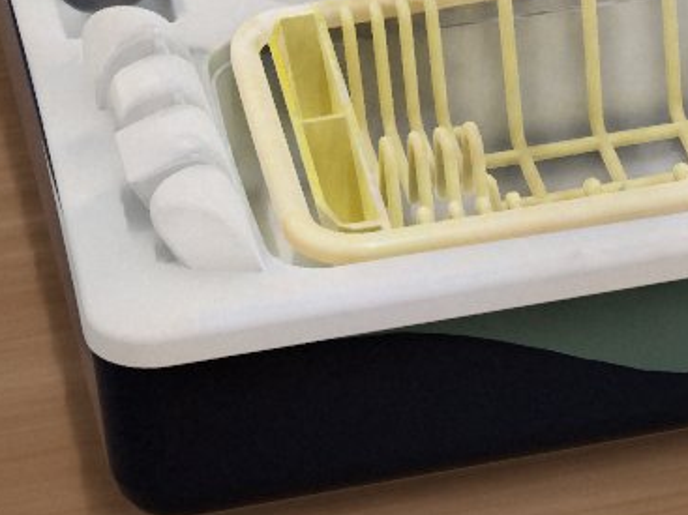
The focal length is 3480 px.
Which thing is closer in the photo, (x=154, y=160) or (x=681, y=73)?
(x=154, y=160)

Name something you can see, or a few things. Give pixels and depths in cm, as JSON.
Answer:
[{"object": "yellow dish rack", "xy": [319, 113], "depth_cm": 104.2}]

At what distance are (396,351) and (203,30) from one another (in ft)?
0.47

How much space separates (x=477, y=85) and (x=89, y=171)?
13.9 centimetres

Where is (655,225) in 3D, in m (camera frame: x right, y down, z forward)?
(0.084, -0.009, 0.934)

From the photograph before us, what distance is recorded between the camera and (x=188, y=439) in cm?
94.8

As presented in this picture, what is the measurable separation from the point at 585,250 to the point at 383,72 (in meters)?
0.14

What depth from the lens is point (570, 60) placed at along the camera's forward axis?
105.4cm

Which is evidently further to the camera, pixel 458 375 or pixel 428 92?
pixel 428 92

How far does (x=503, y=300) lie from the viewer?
0.92 metres

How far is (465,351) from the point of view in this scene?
951 mm

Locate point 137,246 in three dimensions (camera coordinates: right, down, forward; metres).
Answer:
(-0.056, -0.003, 0.942)

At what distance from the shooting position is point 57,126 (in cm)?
99.6

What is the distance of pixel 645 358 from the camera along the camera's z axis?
965 millimetres

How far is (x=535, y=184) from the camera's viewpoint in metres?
1.04

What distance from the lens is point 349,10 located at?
1.03 metres

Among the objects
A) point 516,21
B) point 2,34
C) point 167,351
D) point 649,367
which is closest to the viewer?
point 167,351
